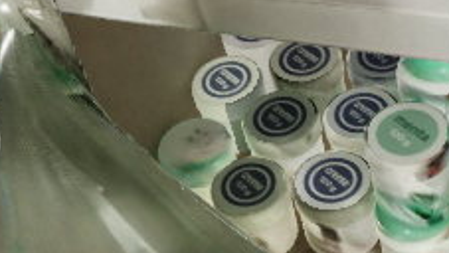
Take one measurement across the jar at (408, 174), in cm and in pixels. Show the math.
Physical size ≈ 7.9 cm
Opposite edges: (408, 101), (408, 220)
Size in the image = 220 − 101 = 119 px
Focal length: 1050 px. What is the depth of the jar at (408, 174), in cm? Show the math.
Depth = focal length × physical size / size in the image = 1050 × 7.9 / 119 = 69.7 cm
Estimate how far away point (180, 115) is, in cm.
83.6
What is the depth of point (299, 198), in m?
0.733
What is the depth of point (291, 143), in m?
0.770
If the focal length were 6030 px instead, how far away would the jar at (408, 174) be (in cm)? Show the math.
Depth = focal length × physical size / size in the image = 6030 × 7.9 / 119 = 400.3 cm
